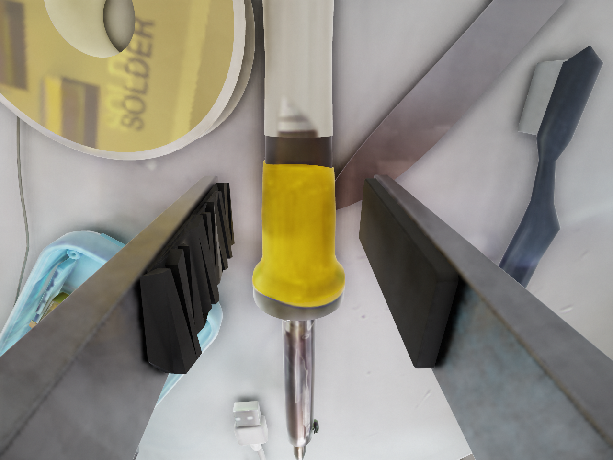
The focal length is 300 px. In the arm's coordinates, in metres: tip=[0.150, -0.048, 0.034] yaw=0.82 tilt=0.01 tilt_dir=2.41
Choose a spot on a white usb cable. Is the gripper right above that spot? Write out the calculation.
White usb cable: at (248, 420)
Spot straight below the gripper: (296, 191)
Gap right in the image ≈ -0.025 m
Gap up in the image ≈ -0.117 m
Image right, in the arm's axes = (cos(yaw), sin(yaw)) = (cos(0.82), sin(0.82)) = (0.682, 0.731)
Image up, in the arm's axes = (-sin(yaw), cos(yaw)) = (-0.731, 0.682)
Move = gap right * image right + gap up * image up = -0.025 * (0.682, 0.731) + (-0.117) * (-0.731, 0.682) = (0.068, -0.098) m
Goal = tip + move = (0.150, -0.048) + (0.068, -0.098) = (0.218, -0.146) m
Distance to move = sqrt(0.068^2 + (-0.098)^2) = 0.119 m
Lined up (within 0.02 m)? 0.119 >= 0.02, so no
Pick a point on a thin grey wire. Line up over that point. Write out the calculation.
Thin grey wire: at (23, 205)
Spot straight below the gripper: (296, 191)
Gap right in the image ≈ -0.092 m
Gap up in the image ≈ -0.004 m
Image right, in the arm's axes = (cos(yaw), sin(yaw)) = (cos(0.82), sin(0.82)) = (0.682, 0.731)
Image up, in the arm's axes = (-sin(yaw), cos(yaw)) = (-0.731, 0.682)
Move = gap right * image right + gap up * image up = -0.092 * (0.682, 0.731) + (-0.004) * (-0.731, 0.682) = (-0.060, -0.070) m
Goal = tip + move = (0.150, -0.048) + (-0.060, -0.070) = (0.090, -0.118) m
Distance to move = sqrt((-0.060)^2 + (-0.070)^2) = 0.092 m
Lined up already (within 0.02 m)? 0.092 >= 0.02, so no
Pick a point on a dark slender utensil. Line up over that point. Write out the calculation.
Dark slender utensil: at (568, 99)
Spot straight below the gripper: (296, 191)
Gap right in the image ≈ 0.075 m
Gap up in the image ≈ 0.030 m
Image right, in the arm's axes = (cos(yaw), sin(yaw)) = (cos(0.82), sin(0.82)) = (0.682, 0.731)
Image up, in the arm's axes = (-sin(yaw), cos(yaw)) = (-0.731, 0.682)
Move = gap right * image right + gap up * image up = 0.075 * (0.682, 0.731) + 0.030 * (-0.731, 0.682) = (0.029, 0.075) m
Goal = tip + move = (0.150, -0.048) + (0.029, 0.075) = (0.179, 0.027) m
Distance to move = sqrt(0.029^2 + 0.075^2) = 0.080 m
Lined up already (within 0.02 m)? 0.080 >= 0.02, so no
